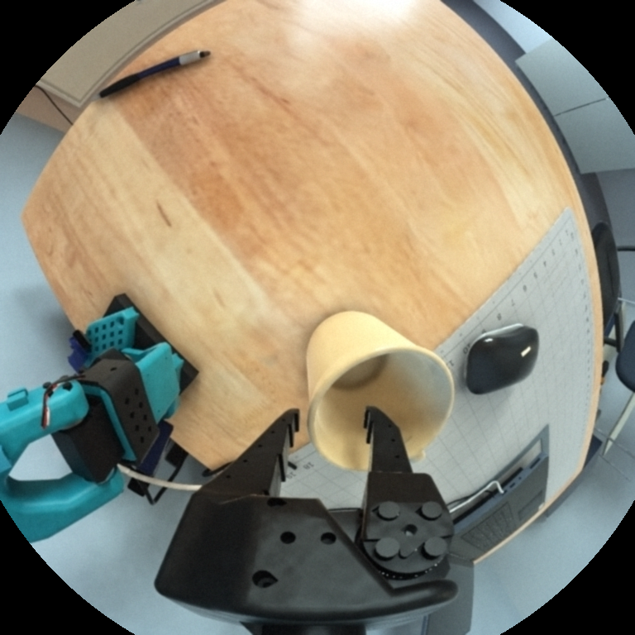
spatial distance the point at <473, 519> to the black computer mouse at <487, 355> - 31.2 cm
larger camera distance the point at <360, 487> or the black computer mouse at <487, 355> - The point at <360, 487>
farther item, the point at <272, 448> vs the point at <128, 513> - The point at <128, 513>
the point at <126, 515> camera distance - 15.5 cm
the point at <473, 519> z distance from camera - 26.0 cm
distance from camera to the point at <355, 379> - 20.9 cm
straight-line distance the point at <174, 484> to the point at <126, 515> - 9.5 cm
